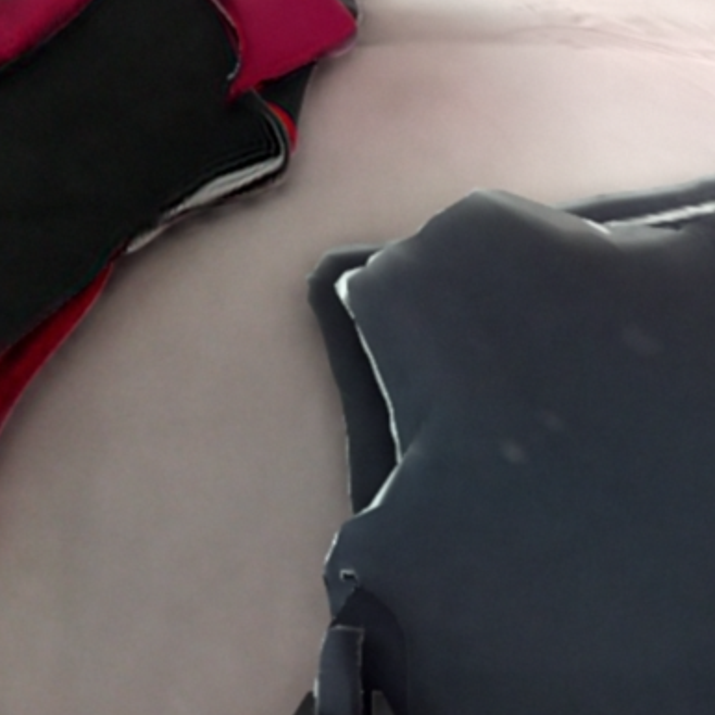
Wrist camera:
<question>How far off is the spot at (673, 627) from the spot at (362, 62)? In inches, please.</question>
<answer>12.9 inches</answer>
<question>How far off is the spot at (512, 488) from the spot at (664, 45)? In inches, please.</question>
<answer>15.8 inches</answer>
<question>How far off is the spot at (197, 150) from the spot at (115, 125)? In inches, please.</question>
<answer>1.4 inches</answer>
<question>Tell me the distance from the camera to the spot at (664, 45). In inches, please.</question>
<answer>12.9 inches</answer>
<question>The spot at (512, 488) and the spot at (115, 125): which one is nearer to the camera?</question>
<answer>the spot at (512, 488)</answer>
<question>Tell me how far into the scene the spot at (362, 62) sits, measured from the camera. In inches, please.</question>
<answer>11.9 inches</answer>
